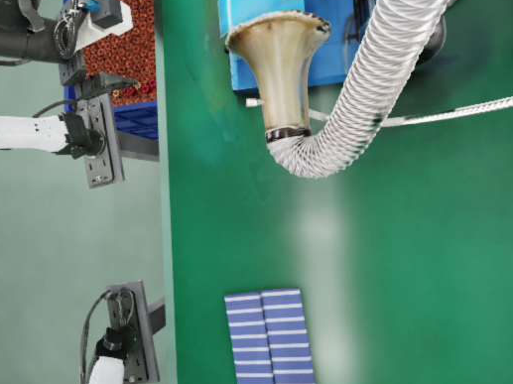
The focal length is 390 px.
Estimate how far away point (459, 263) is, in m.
0.708
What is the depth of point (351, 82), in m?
0.529
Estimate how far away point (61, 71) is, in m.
0.546
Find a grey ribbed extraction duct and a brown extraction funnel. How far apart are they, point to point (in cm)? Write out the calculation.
Grey ribbed extraction duct: pixel (382, 59), depth ~ 47.0 cm
Brown extraction funnel: pixel (270, 46), depth ~ 63.3 cm
Offset across the image ~ 12.9 cm
Depth offset = 63.3 - 47.0 = 16.3 cm
Straight-line distance = sqrt(offset across the image**2 + depth offset**2) = sqrt(12.9**2 + 16.3**2) = 20.8 cm
